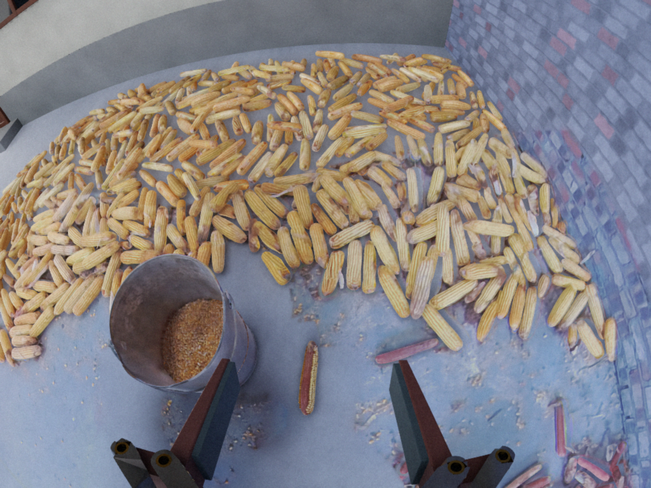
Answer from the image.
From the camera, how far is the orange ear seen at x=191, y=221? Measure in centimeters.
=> That's 107.9 cm.
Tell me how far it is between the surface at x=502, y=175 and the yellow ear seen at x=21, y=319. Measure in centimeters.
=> Looks like 225.5 cm.
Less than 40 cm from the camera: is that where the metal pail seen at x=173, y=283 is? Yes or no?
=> No
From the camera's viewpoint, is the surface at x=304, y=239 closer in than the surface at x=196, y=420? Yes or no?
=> No
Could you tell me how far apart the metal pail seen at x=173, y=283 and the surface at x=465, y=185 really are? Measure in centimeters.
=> Straight line: 112.1 cm.
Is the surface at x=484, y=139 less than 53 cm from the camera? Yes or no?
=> No
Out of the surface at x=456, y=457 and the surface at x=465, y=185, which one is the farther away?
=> Probably the surface at x=465, y=185.
